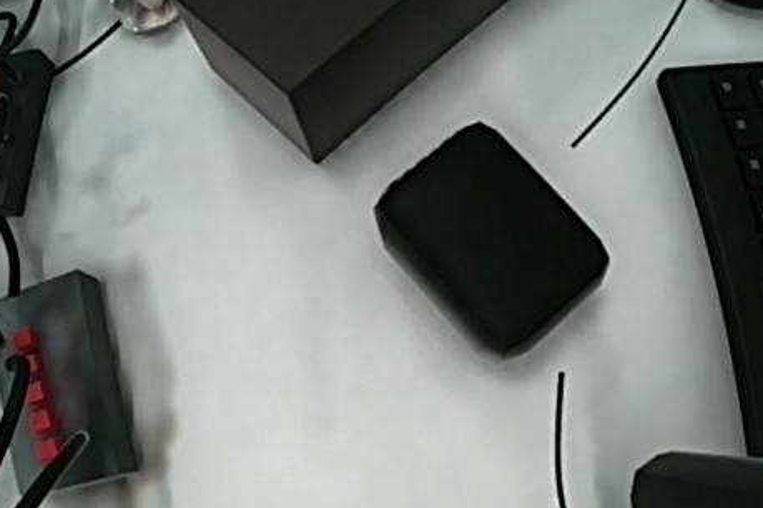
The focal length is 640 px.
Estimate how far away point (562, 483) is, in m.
0.233
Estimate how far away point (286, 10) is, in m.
0.219
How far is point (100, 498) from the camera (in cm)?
25.7
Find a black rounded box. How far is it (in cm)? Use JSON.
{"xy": [434, 216], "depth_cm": 21.4}
